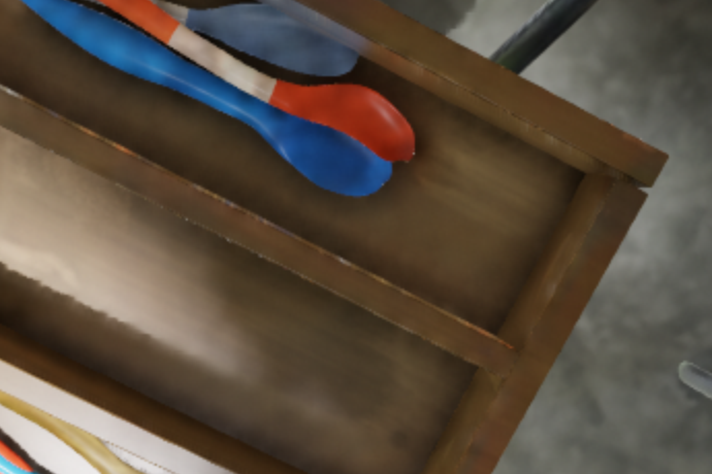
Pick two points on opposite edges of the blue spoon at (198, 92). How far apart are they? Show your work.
Actual span ≈ 11.8 cm
Opposite edges: (35, 11), (383, 185)
Span in the image = √((383 − 35)² + (185 − 11)²) = 389 px
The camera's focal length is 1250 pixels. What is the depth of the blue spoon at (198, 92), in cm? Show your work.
Distance from the camera = focal length × actual span / span in the image = 1250 × 11.8 / 389 = 37.9 cm
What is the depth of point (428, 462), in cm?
41.5
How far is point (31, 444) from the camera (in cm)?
41.3
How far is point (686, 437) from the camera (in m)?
1.16
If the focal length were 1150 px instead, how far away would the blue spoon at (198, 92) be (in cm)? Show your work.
Distance from the camera = focal length × actual span / span in the image = 1150 × 11.8 / 389 = 34.9 cm
